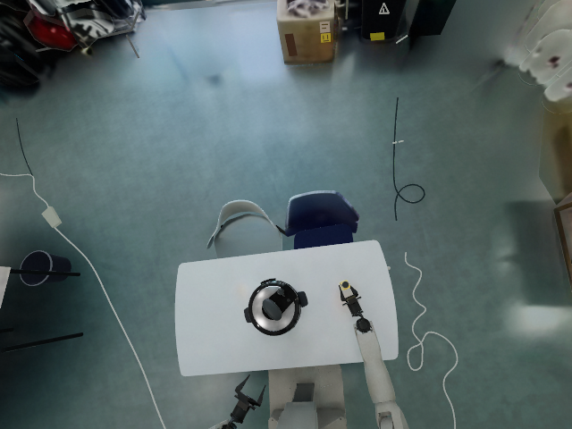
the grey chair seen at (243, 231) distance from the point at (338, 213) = 2.2 ft
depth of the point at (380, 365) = 4.3 ft
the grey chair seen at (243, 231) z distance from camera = 6.8 ft
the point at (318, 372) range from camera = 6.5 ft
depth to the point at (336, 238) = 6.5 ft
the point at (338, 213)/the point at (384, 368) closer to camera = The point at (384, 368)
